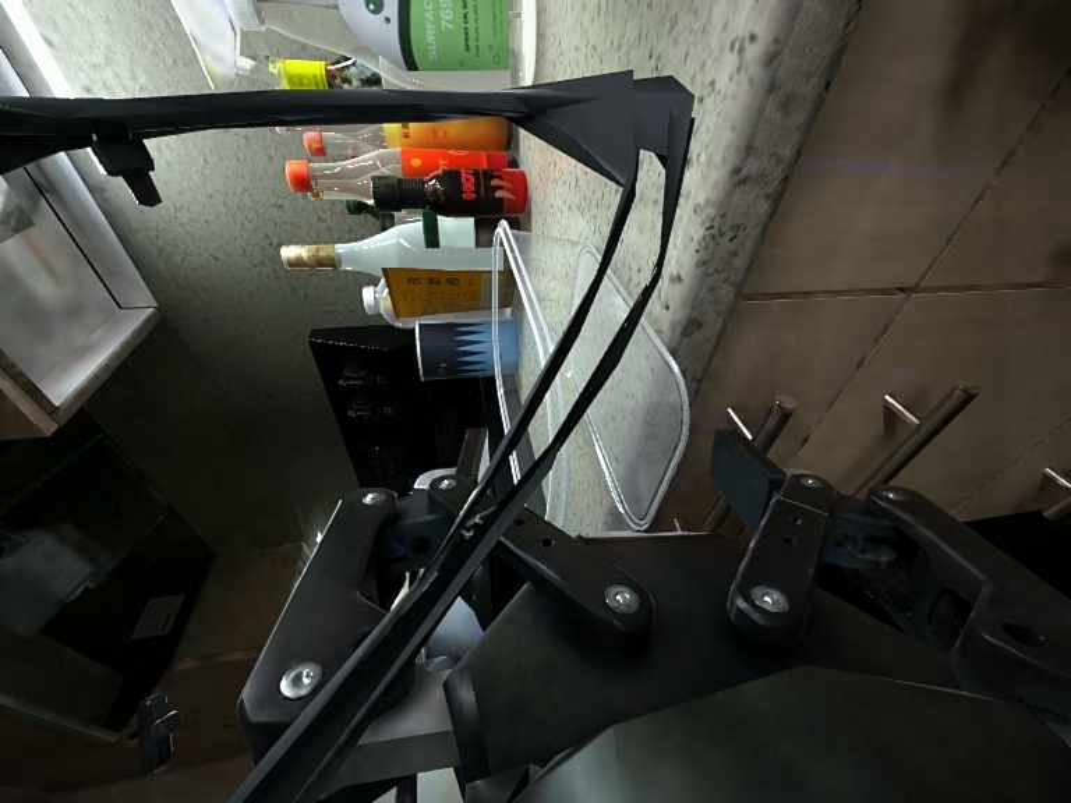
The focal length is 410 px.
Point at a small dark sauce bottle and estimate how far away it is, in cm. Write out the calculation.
Position in the image: (420, 194)
Opposite edges: (397, 193), (528, 193)
Span in pixels = 528 - 397 = 131 px
Real span ~ 13.2 cm
Distance = focal length * real span / span in pixels = 410 * 13.2 / 131 = 41.3 cm
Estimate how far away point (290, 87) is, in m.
0.464
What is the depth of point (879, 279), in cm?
22.1
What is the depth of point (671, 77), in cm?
8.9
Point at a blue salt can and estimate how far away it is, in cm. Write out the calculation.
Position in the image: (476, 338)
Opposite edges: (453, 319), (457, 377)
Span in pixels = sqrt((457 - 453)**2 + (377 - 319)**2) = 58 px
Real span ~ 8.2 cm
Distance = focal length * real span / span in pixels = 410 * 8.2 / 58 = 58.0 cm
